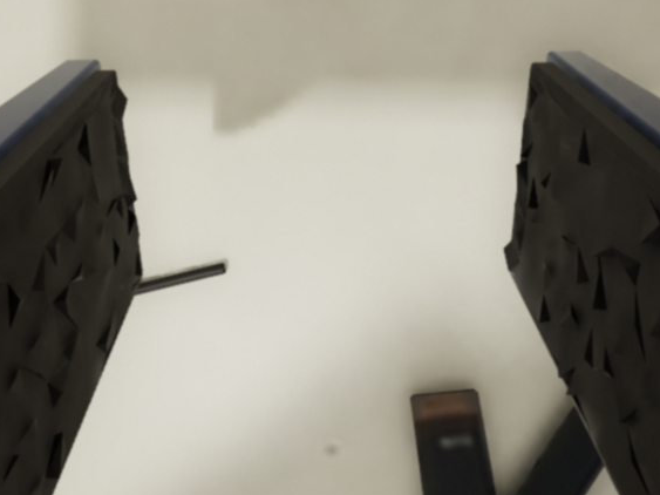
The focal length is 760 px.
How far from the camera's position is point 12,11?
4.89 inches

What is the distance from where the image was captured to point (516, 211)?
3.42 inches

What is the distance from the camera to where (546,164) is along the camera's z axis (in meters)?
0.075

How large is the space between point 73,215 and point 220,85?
0.066 meters

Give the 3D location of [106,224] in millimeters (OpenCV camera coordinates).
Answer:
(-22, -2, 75)

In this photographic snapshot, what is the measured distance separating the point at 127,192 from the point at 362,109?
0.171ft

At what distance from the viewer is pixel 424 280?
0.129m

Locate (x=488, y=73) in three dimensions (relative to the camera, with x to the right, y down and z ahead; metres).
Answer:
(0.025, -0.028, 0.122)

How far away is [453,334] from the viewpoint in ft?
0.429

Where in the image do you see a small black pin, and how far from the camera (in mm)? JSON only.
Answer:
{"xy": [198, 276], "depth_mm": 129}

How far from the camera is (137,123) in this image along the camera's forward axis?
0.127 meters

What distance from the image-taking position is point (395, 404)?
13.4 cm

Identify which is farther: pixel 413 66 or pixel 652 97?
pixel 413 66

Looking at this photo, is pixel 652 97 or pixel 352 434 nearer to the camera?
pixel 652 97

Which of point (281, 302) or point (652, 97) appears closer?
point (652, 97)

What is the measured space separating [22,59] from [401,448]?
94 mm

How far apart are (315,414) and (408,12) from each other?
0.230 ft

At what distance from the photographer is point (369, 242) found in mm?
129
